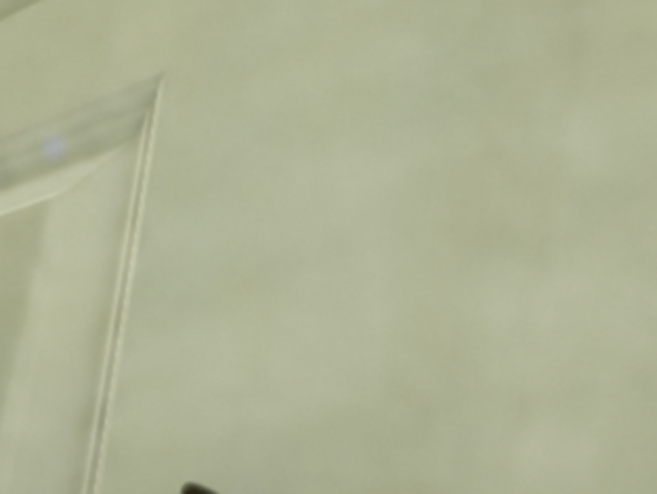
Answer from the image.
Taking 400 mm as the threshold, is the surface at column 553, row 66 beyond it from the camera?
nope
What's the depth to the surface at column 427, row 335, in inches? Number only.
8.1
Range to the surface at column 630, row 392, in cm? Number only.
17.8
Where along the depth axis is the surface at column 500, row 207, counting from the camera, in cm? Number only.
21.7
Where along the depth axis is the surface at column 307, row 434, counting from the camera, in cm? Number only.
20.5
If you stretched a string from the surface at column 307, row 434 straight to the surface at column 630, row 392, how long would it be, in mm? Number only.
77
